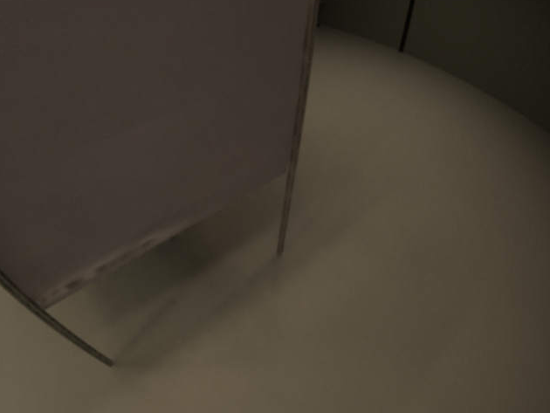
Query: Compared with the point at (414, 365), is the point at (380, 313) farther from the camera? Return JSON.
Result: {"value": true}
Query: Compared with the point at (89, 395), is the point at (358, 179) farther from the camera? Return JSON.
Result: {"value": true}
Query: Compared with the point at (197, 294), is the point at (312, 364) farther from the camera? Return JSON.
Result: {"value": false}
Query: From this vantage point, how far off is the point at (363, 333) in meters? Return JSON.
Result: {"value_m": 1.6}
Query: I want to know how far the point at (358, 179) is from the point at (363, 333). Measure in meters. Return JSON.
Result: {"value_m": 1.4}
Query: Could you work out the distance between the point at (380, 313) and the point at (197, 294) in meters? Return JSON.
Result: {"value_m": 1.1}
